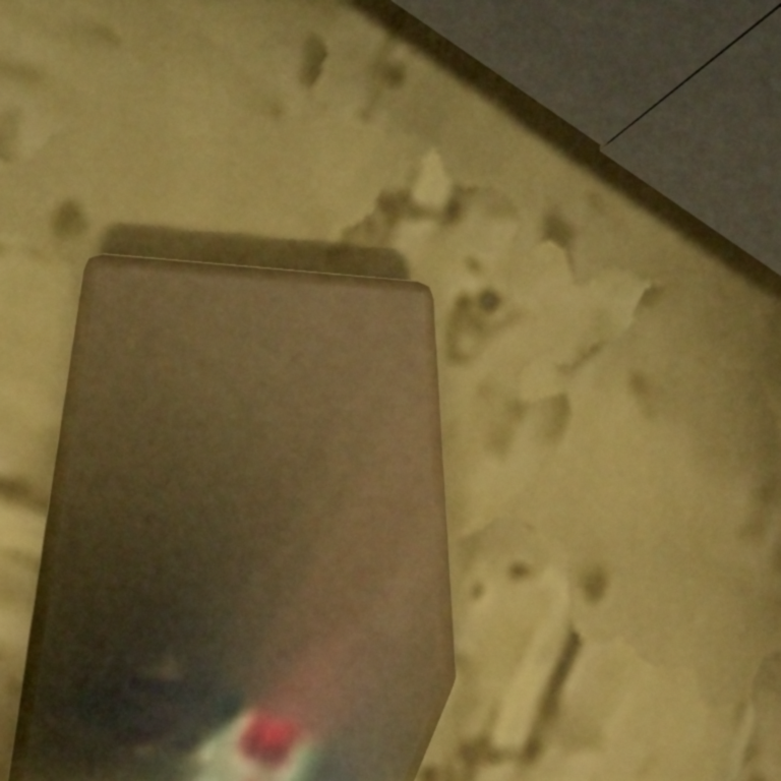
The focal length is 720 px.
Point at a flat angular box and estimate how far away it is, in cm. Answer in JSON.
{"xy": [237, 636], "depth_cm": 18.4}
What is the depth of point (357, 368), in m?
0.192
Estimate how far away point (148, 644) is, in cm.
18.0
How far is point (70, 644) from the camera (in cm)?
17.7
